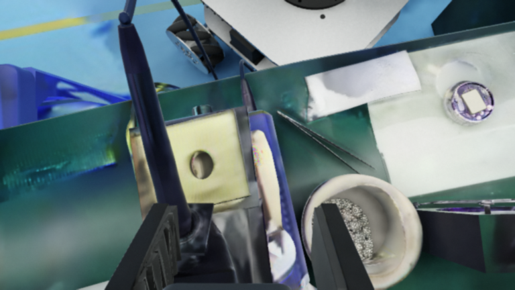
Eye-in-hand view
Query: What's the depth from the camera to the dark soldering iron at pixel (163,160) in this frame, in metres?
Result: around 0.176m
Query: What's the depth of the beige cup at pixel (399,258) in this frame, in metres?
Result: around 0.302m
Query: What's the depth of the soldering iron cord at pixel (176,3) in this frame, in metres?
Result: around 0.248m
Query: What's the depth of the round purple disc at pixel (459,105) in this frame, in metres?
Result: around 0.361m
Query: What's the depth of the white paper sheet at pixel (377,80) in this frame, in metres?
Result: around 0.375m
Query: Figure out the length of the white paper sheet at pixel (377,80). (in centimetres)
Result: around 12.1cm
